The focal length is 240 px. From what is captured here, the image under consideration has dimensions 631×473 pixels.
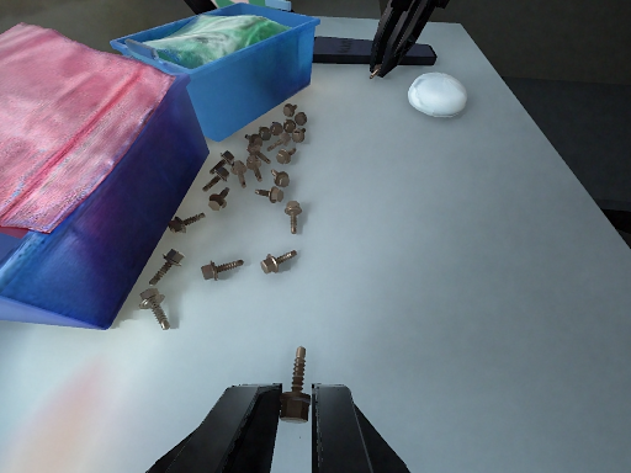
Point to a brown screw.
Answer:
(300, 399)

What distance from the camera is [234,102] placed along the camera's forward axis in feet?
0.61

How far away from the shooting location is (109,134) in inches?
3.98

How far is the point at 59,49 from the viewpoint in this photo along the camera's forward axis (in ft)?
0.39

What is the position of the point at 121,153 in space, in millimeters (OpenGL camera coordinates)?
(-80, 34, -98)

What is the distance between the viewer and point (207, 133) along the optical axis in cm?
19.4

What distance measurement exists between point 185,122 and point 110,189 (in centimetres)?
7.1

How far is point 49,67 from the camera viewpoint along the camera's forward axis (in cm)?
11.2

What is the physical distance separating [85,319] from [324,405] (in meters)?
0.11

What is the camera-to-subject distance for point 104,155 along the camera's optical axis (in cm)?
9.5

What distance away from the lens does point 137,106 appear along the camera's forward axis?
11.4cm

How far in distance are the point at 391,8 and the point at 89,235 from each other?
1.014ft

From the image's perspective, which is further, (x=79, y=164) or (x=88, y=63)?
(x=88, y=63)

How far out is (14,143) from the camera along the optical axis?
0.09m

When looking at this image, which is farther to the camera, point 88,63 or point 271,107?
point 271,107

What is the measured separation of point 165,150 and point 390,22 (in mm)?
252

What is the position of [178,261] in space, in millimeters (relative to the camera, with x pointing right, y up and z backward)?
(-73, -13, -126)

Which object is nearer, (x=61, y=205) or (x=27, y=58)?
(x=61, y=205)
